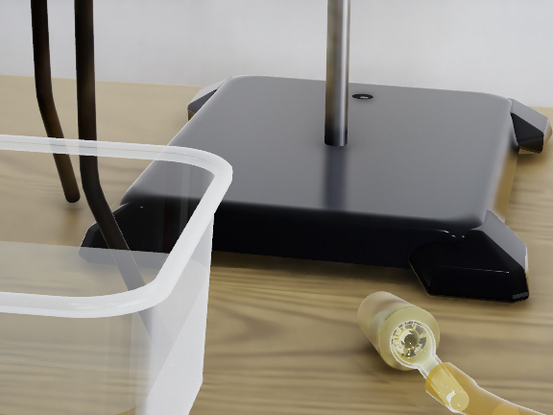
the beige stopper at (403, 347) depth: 52.7 centimetres
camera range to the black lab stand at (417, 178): 65.4 centimetres
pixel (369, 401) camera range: 51.8 centimetres
